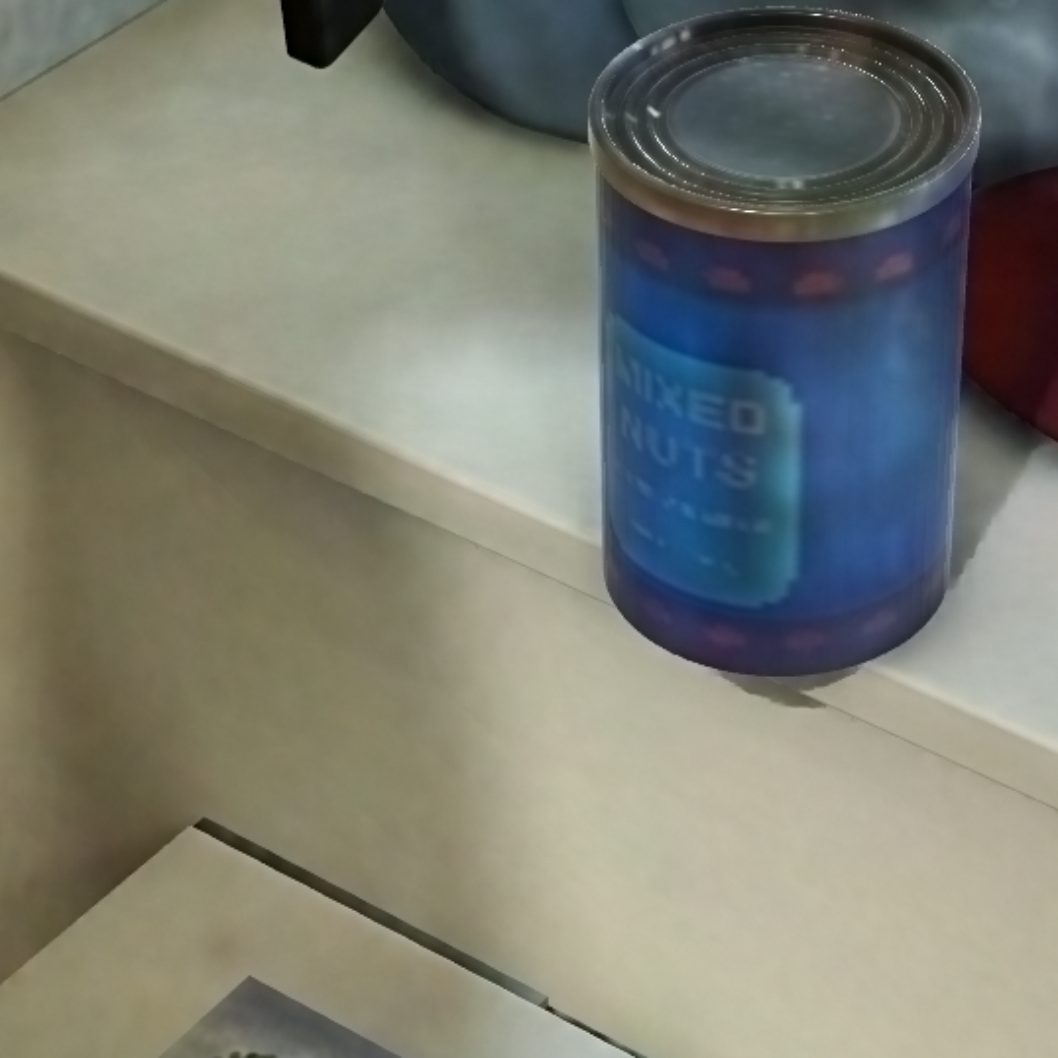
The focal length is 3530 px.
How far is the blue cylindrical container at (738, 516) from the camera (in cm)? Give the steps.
Actual size: about 7.2 cm
Edge pixels: (599, 441), (957, 445)
Size in pixels = sqrt((957 - 599)^2 + (445 - 441)^2) = 358 px
Depth = focal length * actual size / size in pixels = 3530 * 7.2 / 358 = 71.0 cm
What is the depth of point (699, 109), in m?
0.682
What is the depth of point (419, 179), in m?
0.870
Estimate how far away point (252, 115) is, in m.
0.895
